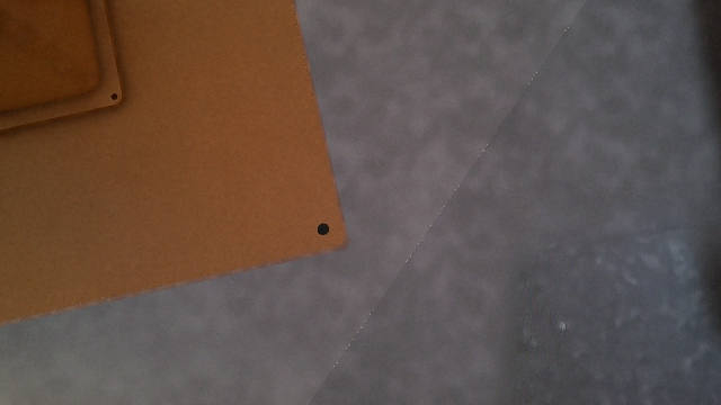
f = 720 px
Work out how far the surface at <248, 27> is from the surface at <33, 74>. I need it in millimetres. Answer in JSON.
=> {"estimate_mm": 218}
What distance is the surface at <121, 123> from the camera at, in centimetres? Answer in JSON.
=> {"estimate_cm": 74.7}
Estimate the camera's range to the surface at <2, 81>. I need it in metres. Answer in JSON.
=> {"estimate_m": 0.649}
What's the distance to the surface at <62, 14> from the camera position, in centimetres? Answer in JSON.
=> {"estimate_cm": 66.5}
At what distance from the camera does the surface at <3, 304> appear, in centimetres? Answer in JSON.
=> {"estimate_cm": 73.2}
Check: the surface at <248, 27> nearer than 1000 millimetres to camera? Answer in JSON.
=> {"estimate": true}
